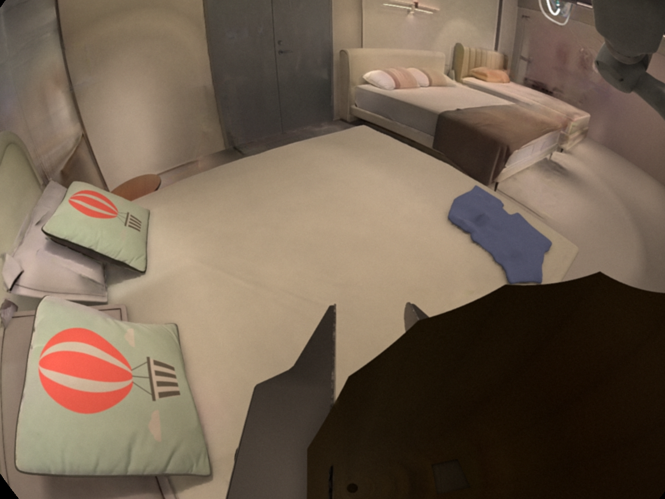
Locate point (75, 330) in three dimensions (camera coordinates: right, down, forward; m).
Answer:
(-0.559, 0.182, 0.420)

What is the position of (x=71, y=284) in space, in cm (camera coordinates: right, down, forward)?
(-85.8, 12.4, 64.8)

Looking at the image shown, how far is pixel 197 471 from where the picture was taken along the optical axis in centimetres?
40.4

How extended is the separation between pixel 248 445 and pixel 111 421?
1.907ft

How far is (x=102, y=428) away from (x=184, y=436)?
17.2cm

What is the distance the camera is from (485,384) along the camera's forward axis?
21 millimetres

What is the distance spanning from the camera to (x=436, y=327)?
17 mm

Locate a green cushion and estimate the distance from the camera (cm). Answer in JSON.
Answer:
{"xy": [90, 213], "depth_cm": 74.0}

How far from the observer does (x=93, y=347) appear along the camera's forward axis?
0.424m

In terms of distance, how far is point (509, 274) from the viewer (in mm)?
788

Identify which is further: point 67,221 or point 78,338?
point 67,221

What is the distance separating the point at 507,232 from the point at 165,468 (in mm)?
1249

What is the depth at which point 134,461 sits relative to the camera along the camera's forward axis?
328mm

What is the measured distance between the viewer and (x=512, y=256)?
84.7 cm

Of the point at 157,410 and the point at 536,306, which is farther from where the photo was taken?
the point at 157,410

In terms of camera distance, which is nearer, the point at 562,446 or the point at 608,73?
the point at 562,446

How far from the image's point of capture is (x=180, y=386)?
523mm
